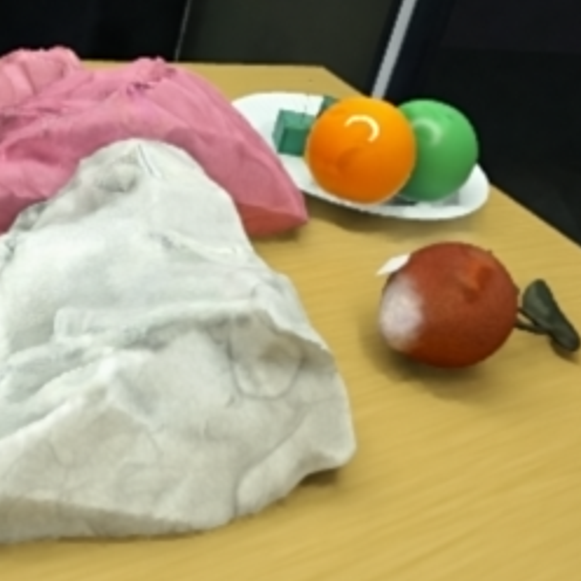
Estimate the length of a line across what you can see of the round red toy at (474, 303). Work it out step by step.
Physical span ~ 6.6 cm
Edge pixels: (466, 244), (483, 360)
Span in the image = sqrt((483 - 466)**2 + (360 - 244)**2) = 117 px
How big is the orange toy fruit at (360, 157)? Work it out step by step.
Physical span ~ 7.7 cm
Edge pixels: (360, 98), (360, 206)
Span in the image = 206 - 98 = 108 px
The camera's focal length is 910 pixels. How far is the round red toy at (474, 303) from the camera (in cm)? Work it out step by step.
Depth = focal length * physical span / span in the image = 910 * 6.6 / 117 = 51.3 cm
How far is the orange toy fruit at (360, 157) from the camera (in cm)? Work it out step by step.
Depth = focal length * physical span / span in the image = 910 * 7.7 / 108 = 64.9 cm
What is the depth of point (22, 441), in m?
0.351
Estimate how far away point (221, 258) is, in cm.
49.8
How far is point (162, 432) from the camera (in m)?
0.381
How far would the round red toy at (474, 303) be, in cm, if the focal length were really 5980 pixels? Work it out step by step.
Depth = focal length * physical span / span in the image = 5980 * 6.6 / 117 = 337.3 cm
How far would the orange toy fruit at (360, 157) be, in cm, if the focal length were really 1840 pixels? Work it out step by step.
Depth = focal length * physical span / span in the image = 1840 * 7.7 / 108 = 131.2 cm
